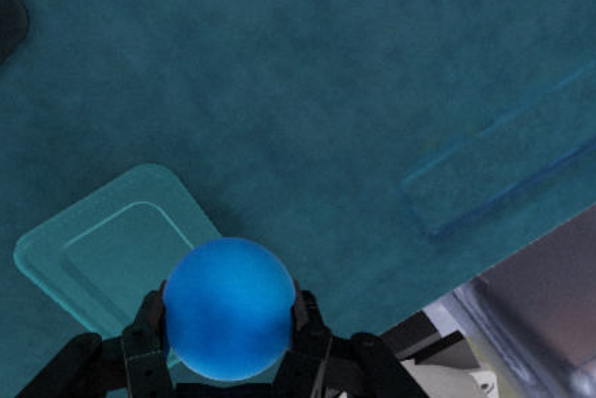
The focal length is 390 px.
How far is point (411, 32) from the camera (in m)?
0.230
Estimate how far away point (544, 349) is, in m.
0.402
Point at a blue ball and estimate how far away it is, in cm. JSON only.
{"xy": [238, 335], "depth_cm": 15.4}
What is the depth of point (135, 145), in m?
0.235
